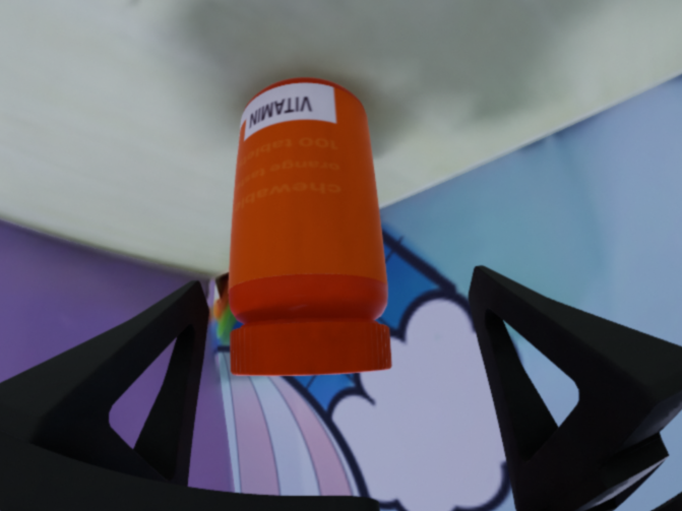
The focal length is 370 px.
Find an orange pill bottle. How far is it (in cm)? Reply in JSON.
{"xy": [322, 178], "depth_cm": 11.0}
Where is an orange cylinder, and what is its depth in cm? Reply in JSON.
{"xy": [308, 347], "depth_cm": 8.8}
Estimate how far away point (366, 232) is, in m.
0.110
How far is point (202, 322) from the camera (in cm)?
10.9
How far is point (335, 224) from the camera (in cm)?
10.5
